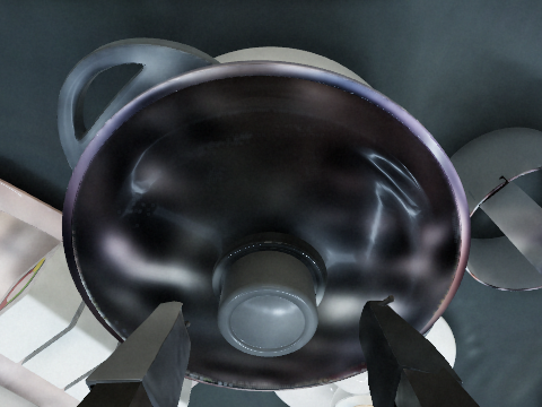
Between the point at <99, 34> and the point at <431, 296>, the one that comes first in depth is the point at <431, 296>.
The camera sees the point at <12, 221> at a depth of twenty centimetres.
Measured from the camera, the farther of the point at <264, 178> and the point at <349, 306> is the point at <349, 306>.
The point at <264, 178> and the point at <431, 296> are seven centimetres apart.
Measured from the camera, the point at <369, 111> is eleven centimetres away.
